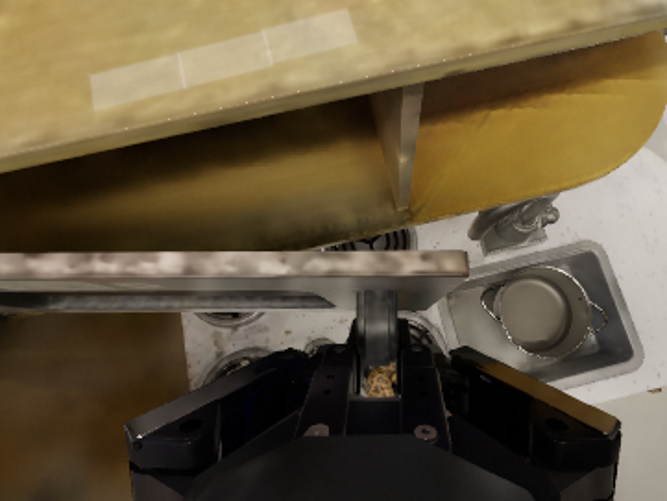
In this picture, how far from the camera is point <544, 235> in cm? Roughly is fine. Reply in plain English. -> I'd estimate 49 cm.
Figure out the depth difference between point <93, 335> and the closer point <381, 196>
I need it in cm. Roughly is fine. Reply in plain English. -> Just about 10 cm.
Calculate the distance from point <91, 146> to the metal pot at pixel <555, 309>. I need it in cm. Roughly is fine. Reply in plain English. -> Looks like 60 cm.
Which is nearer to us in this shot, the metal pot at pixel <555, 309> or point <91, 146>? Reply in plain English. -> Looks like point <91, 146>.
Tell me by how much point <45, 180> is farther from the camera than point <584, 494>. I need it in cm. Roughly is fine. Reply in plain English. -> Around 26 cm deeper.
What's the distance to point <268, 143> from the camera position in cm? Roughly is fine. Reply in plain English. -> Roughly 32 cm from the viewpoint.
